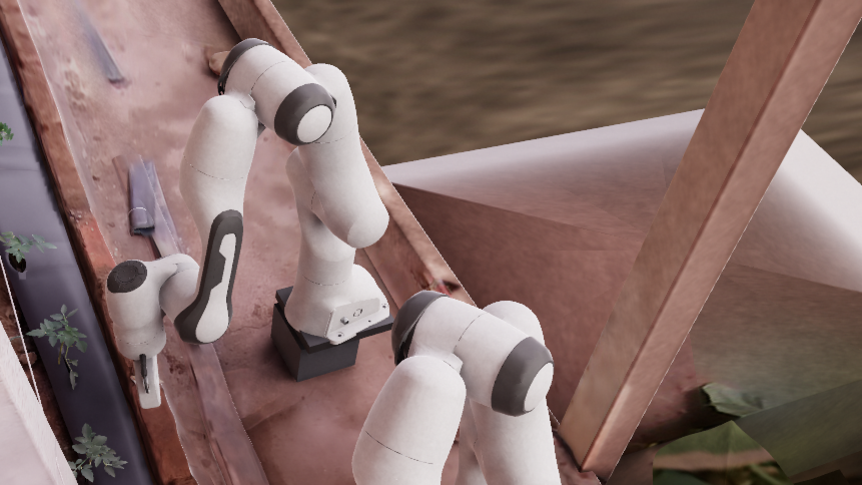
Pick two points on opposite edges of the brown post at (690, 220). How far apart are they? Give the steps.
Physical size ≈ 12.7 cm
Edges: (660, 204), (735, 245)
Apparent size = √((735 - 660)² + (245 - 204)²) = 85 px
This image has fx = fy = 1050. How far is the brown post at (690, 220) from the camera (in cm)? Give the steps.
Distance from the camera = focal length × physical size / apparent size = 1050 × 12.7 / 85 = 156.9 cm
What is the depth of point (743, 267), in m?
2.69
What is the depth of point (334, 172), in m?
1.85
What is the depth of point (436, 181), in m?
2.77
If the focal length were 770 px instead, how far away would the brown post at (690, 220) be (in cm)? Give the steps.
Distance from the camera = focal length × physical size / apparent size = 770 × 12.7 / 85 = 115.0 cm
